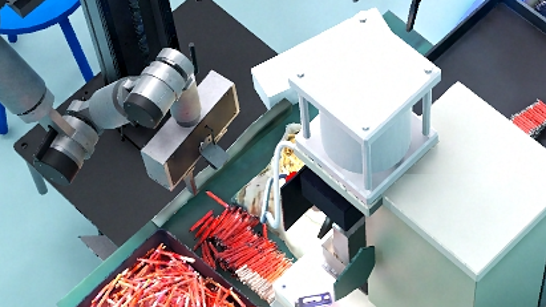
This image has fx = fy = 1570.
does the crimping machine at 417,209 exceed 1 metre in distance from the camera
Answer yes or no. Yes.
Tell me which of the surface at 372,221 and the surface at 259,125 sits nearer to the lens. Comparing the surface at 372,221 with the surface at 259,125, the nearer to the camera is the surface at 372,221.
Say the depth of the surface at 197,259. The distance between the camera and the surface at 197,259 comes out to 2.36 metres.
